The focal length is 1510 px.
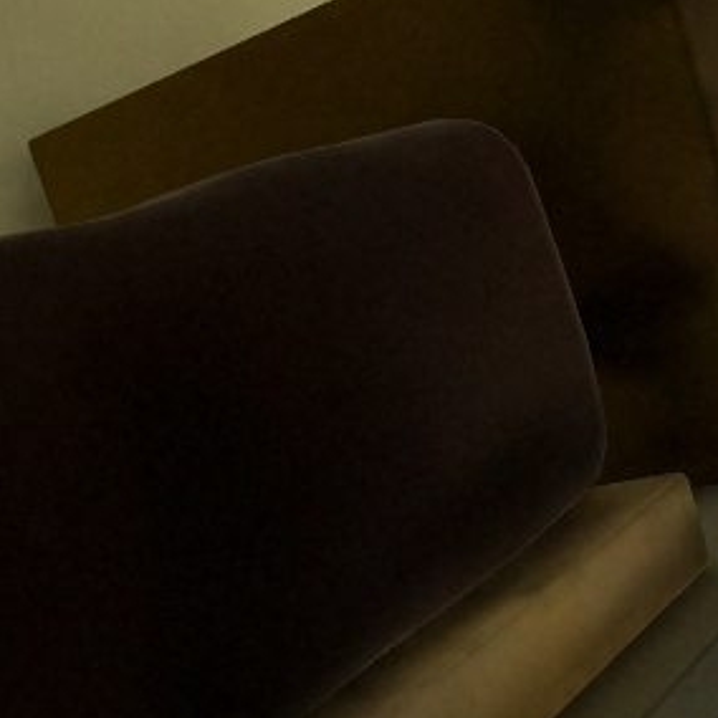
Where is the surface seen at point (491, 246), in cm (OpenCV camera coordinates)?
(2.9, -2.5, 34.4)

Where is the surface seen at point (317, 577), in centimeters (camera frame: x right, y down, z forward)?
(-0.7, 3.9, 27.1)

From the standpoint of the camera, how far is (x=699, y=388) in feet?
1.528

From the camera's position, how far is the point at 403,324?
30.9cm

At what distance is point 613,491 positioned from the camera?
391 millimetres

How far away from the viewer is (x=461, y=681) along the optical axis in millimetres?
292

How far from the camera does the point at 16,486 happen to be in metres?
0.224

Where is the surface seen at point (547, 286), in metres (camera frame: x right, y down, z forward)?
(0.044, -0.016, 0.362)

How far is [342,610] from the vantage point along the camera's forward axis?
27.5cm

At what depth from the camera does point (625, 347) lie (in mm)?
475

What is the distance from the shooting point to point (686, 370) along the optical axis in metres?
0.466

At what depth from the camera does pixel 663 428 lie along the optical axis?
1.558 feet
